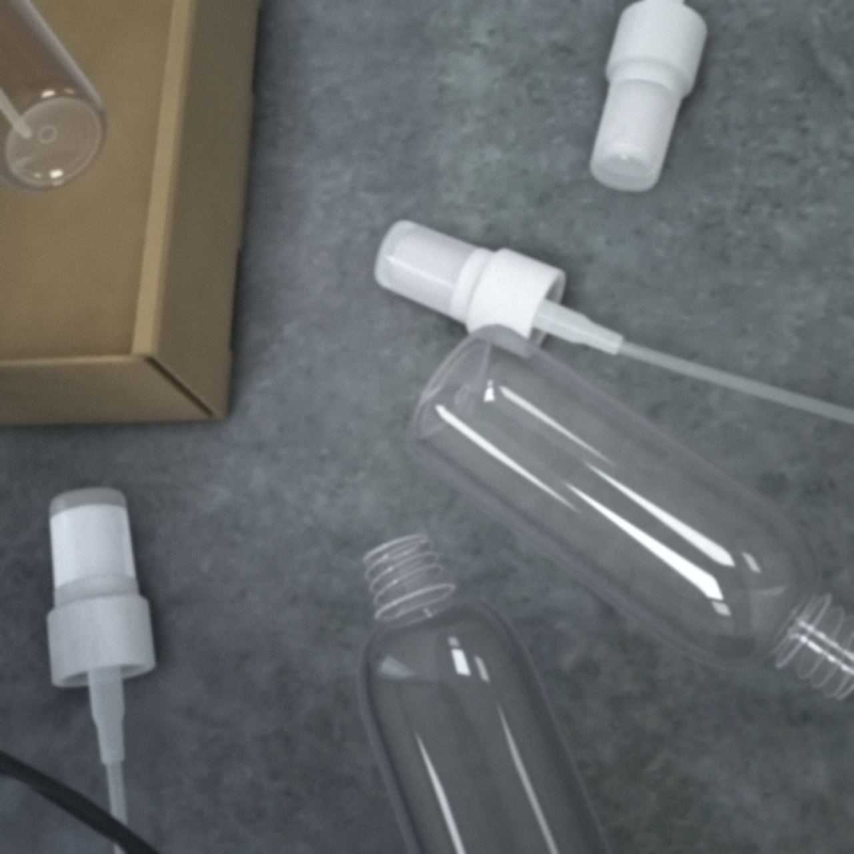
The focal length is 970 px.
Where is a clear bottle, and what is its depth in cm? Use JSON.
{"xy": [571, 481], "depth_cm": 20.2}
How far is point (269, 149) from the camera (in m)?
0.283
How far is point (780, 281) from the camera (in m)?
0.248
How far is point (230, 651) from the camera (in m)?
0.240
